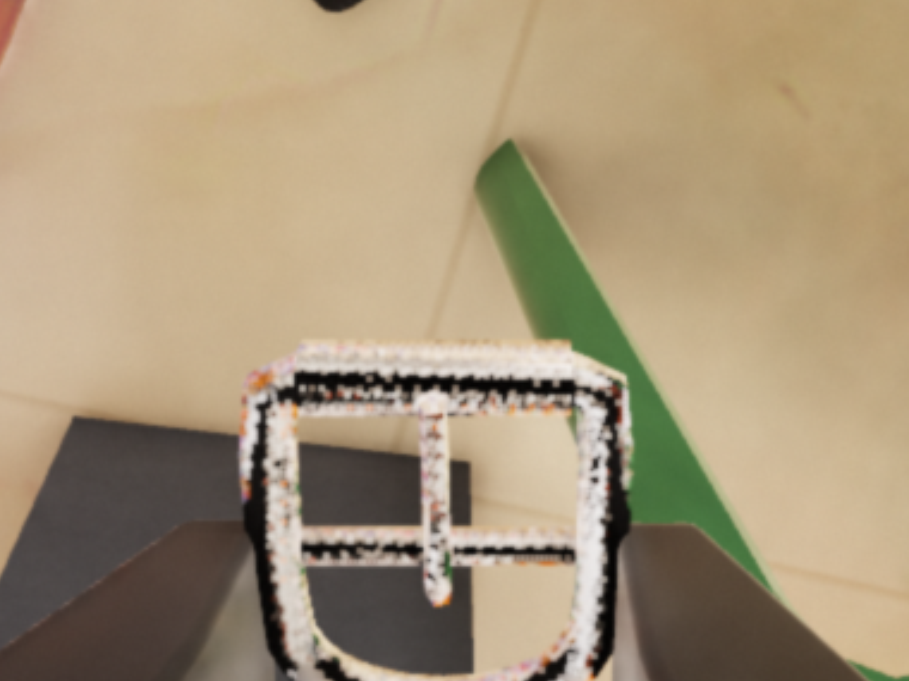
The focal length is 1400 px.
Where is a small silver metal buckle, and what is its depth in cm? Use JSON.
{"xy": [269, 474], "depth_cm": 6.7}
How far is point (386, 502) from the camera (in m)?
0.473
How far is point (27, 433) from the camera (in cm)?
49.4
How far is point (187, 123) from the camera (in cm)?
45.3
